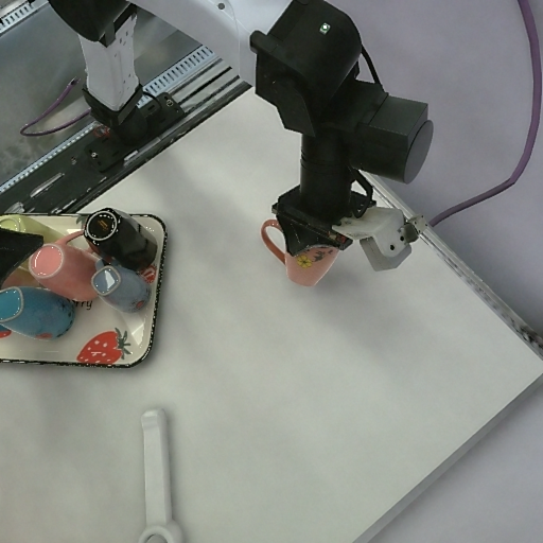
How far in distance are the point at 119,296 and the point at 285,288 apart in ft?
0.852

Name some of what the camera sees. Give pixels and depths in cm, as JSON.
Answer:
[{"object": "black mug", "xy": [114, 242], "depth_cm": 57.1}, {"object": "grey blue mug", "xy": [108, 283], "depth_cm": 57.3}]

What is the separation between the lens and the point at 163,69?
2.597ft

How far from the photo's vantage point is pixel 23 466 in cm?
60.0

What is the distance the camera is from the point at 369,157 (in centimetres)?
34.3

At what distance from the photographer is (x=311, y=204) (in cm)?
41.8

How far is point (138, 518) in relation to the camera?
56.3 centimetres

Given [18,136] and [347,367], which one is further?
[18,136]

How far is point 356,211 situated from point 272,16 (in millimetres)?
194

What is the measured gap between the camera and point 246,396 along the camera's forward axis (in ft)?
1.955

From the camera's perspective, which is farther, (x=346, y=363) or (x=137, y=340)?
(x=137, y=340)

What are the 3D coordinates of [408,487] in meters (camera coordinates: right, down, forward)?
(0.193, 0.303, 0.539)

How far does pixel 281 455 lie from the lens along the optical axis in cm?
56.7

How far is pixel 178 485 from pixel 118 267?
0.337 metres

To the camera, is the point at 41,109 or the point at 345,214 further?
the point at 41,109

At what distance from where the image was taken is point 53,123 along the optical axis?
780mm

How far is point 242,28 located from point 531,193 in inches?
14.97

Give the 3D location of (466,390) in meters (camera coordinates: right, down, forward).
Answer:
(0.287, 0.176, 0.567)
